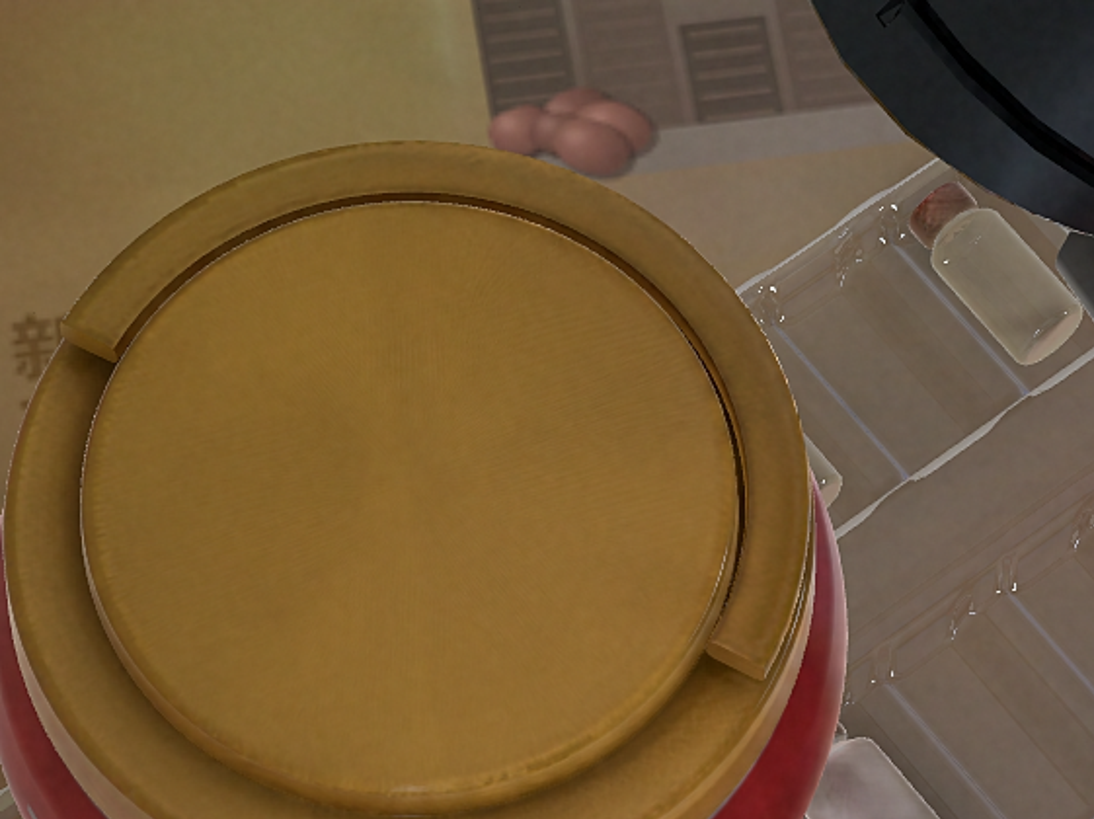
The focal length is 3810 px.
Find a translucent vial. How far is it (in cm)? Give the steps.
Pixel: (960, 250)
Opposite edges: (926, 197), (1060, 346)
Size in the image = sqrt((1060 - 926)^2 + (346 - 197)^2) = 200 px
Actual size ≈ 4.4 cm
Distance from the camera = focal length * actual size / size in the image = 3810 * 4.4 / 200 = 83.8 cm
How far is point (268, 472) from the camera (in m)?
0.572
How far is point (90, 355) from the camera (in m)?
0.588
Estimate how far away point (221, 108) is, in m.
0.854
